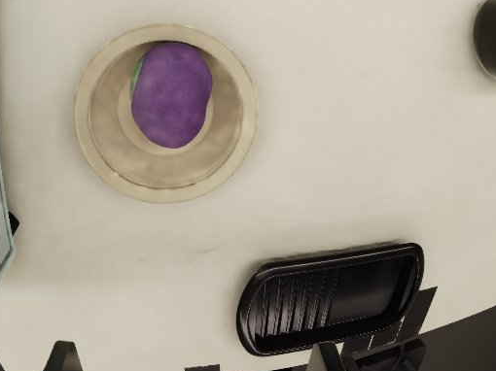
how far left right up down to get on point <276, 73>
Needs 7.6 cm to the right and 7.9 cm up to point at point <276, 73>.

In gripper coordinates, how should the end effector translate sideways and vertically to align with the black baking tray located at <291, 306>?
In the end effector's frame, pointing the fingers straight at the black baking tray located at <291, 306> calls for a shift of 12.0 cm to the right and 20.5 cm down.

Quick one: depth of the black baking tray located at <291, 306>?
Estimated at 44.1 cm.

